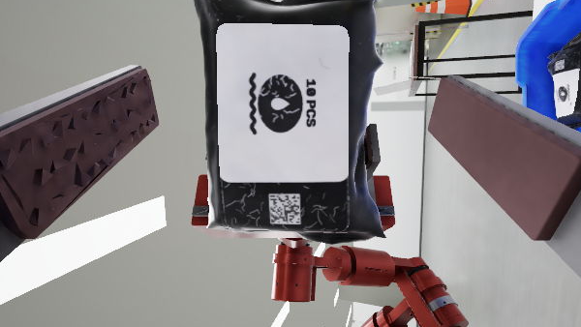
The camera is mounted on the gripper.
the black packet @ column 300, row 42 above/below tool axis (wrist cam): up: 1.5 cm
fingertip-to-pixel column 312, row 28 lateral offset: right: 0.6 cm
fingertips to the black packet @ column 300, row 42 along approach axis: 2.8 cm
